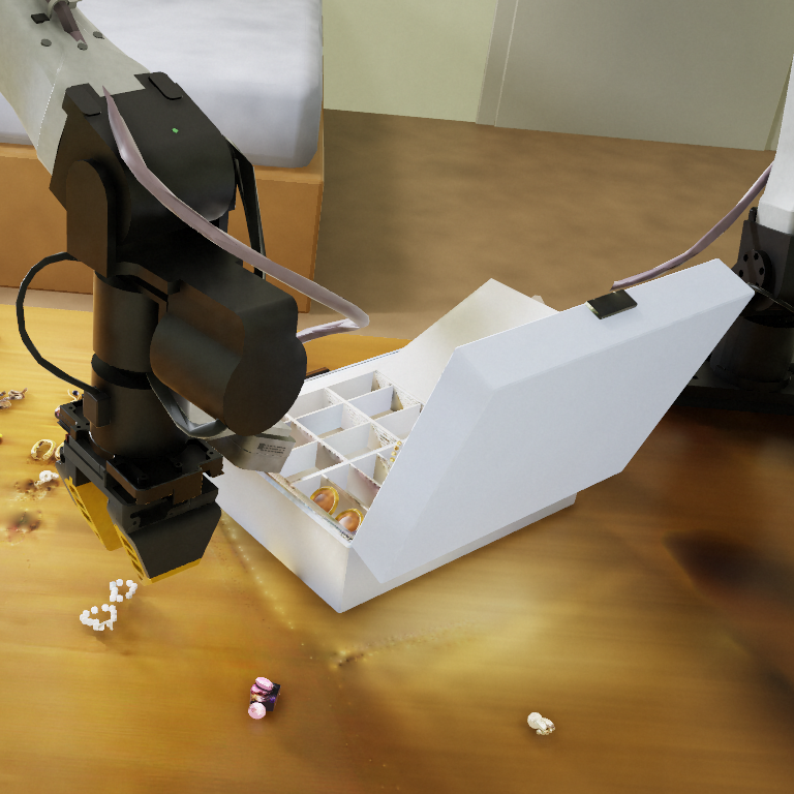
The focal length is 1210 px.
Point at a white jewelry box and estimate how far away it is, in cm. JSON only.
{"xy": [543, 405], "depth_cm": 65.3}
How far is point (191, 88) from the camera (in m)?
2.488
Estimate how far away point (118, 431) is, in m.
0.668
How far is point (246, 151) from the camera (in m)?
2.551
